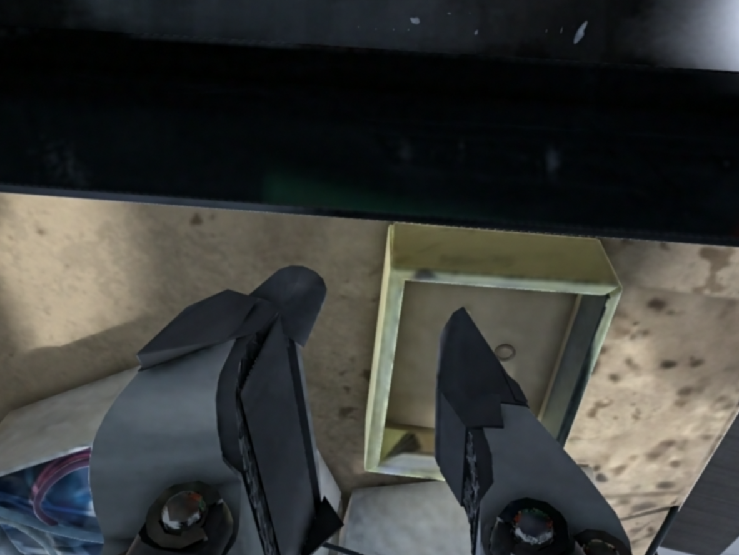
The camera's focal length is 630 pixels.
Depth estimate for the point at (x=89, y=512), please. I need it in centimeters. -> 29.6cm.
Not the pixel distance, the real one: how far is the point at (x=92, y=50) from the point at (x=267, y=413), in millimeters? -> 173mm.
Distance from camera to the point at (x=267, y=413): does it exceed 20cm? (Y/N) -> N.
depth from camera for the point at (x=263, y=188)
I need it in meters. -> 0.153m.
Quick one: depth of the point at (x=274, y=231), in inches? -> 10.1in.
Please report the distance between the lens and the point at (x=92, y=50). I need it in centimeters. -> 21.6cm.
